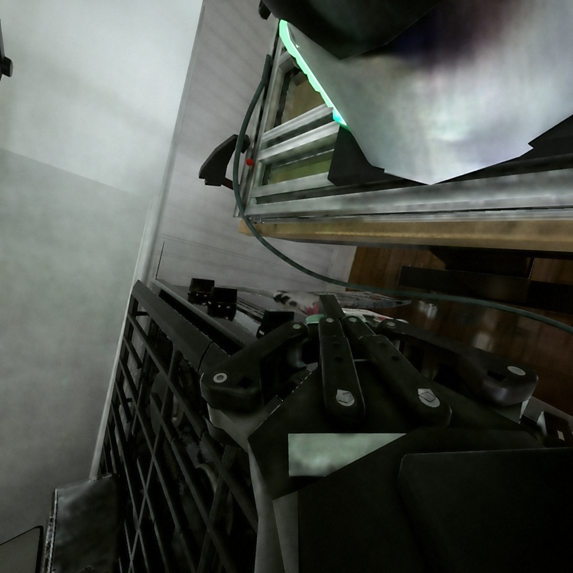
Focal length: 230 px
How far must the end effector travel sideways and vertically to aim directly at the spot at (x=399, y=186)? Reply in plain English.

Correction is 59 millimetres to the right and 85 millimetres up.

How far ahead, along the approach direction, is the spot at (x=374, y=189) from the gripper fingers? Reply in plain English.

Around 52 millimetres to go.

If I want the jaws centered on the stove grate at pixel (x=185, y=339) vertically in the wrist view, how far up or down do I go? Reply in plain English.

Shift 78 millimetres down to line up.

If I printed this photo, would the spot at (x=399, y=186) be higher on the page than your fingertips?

Yes.

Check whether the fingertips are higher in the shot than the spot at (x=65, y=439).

Yes.

